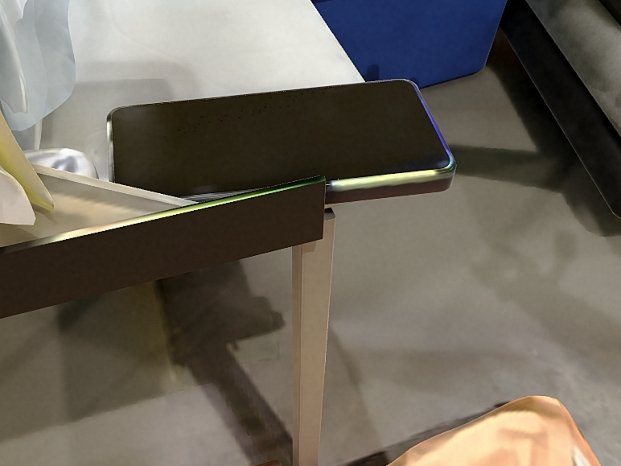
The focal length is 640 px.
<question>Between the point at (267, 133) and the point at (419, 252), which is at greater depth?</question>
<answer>the point at (419, 252)</answer>
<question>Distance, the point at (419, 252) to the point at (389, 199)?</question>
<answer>9.8 centimeters</answer>
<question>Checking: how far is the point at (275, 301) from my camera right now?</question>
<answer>75.3 centimeters</answer>
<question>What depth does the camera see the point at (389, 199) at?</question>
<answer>87.0 centimeters</answer>
